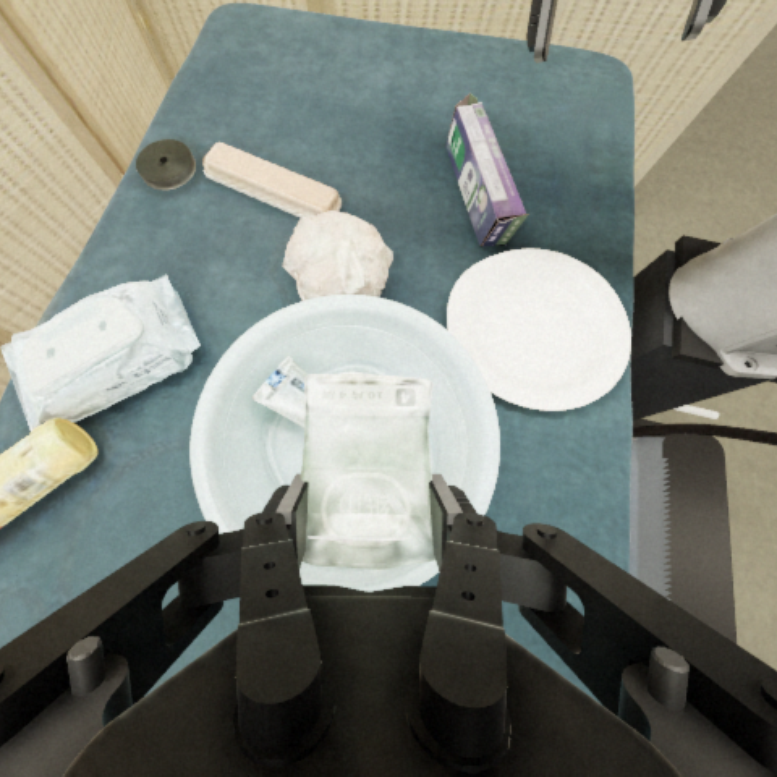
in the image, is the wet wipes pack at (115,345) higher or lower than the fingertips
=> Higher.
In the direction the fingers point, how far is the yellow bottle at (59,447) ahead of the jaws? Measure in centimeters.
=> 18.3 cm.
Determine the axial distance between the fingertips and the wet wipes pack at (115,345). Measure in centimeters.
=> 21.2 cm.
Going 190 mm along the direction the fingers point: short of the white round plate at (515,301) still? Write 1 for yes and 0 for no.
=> 1
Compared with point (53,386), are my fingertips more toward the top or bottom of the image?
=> Bottom.
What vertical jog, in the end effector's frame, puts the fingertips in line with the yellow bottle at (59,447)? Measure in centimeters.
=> Down by 3.8 cm.
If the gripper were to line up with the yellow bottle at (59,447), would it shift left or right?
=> Left.
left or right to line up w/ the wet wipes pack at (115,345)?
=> Left.
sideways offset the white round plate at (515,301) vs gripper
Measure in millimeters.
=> Right by 181 mm.
